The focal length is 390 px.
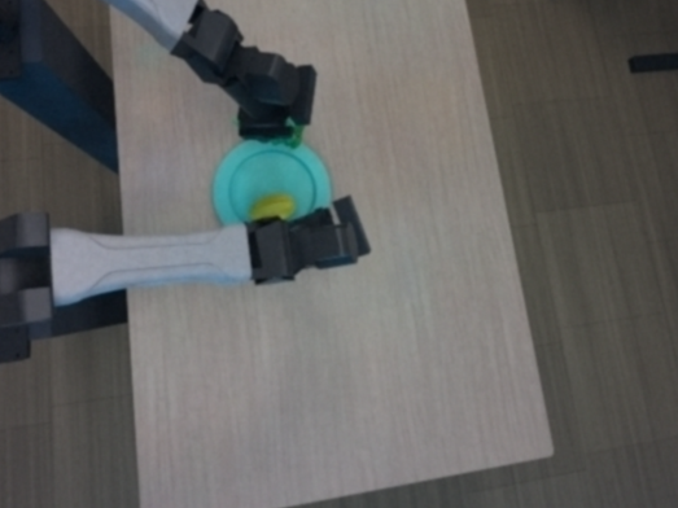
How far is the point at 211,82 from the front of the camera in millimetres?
521

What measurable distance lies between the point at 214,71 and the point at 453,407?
2.509ft

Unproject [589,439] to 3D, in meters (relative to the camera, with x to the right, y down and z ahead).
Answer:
(1.008, 0.745, 1.648)

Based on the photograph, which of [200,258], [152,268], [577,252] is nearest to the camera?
[152,268]

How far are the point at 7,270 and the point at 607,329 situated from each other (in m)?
2.00

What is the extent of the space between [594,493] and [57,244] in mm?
2046

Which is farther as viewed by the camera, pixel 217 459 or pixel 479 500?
pixel 479 500

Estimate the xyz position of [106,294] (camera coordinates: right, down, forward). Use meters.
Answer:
(-0.518, 0.088, 0.844)

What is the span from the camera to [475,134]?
893 millimetres

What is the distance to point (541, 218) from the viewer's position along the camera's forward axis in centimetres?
171.4

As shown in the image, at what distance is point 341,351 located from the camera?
2.651ft

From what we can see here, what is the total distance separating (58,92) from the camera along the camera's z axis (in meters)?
0.77

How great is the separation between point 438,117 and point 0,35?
34.33 inches

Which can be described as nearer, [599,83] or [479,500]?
[479,500]

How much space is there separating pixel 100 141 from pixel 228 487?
924mm

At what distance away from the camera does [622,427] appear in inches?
65.83

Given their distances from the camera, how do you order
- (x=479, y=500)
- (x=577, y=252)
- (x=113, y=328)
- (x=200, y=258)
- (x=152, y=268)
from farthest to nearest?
(x=577, y=252)
(x=479, y=500)
(x=113, y=328)
(x=200, y=258)
(x=152, y=268)

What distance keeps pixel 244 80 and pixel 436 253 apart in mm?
536

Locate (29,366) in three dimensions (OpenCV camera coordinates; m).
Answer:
(-1.139, 0.406, 1.394)

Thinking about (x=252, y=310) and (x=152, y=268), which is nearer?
(x=152, y=268)

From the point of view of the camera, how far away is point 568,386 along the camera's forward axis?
165.8cm

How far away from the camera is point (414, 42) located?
0.90 m

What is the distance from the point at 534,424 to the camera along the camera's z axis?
0.85m
